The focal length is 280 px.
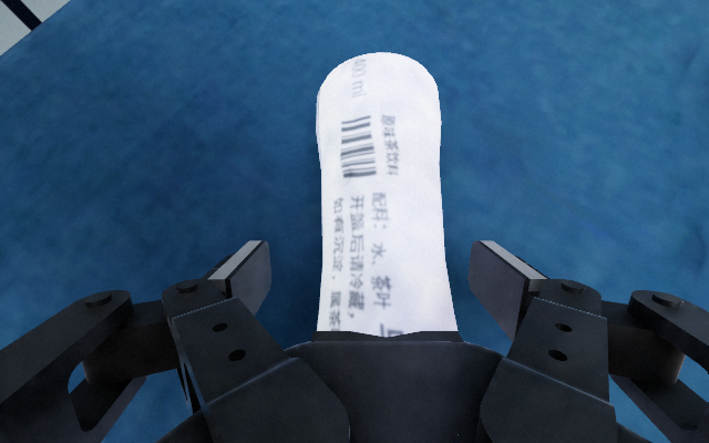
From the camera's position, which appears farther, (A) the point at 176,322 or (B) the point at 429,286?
(B) the point at 429,286

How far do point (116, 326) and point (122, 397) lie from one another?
0.67 inches

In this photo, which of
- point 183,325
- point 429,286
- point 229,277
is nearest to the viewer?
point 183,325

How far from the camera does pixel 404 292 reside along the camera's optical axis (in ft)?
0.325

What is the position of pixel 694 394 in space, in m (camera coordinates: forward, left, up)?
(0.065, -0.079, -0.040)

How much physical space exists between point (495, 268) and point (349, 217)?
0.183ft

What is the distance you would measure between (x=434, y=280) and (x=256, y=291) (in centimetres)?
6.6

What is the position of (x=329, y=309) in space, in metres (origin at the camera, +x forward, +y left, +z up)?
(0.108, 0.010, -0.034)

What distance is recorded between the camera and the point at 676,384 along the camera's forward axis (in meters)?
0.068

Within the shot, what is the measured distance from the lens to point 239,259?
0.095 m

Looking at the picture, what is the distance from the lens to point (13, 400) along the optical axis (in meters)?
0.043

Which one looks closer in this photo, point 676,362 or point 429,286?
point 676,362

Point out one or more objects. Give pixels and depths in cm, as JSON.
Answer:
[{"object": "white bottle", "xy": [373, 202], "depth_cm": 10.8}]

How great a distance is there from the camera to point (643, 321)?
6.7cm

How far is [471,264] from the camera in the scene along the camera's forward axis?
11.9 centimetres

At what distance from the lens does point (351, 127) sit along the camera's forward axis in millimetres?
118

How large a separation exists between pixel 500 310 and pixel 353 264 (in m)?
0.053

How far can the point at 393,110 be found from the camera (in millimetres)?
116
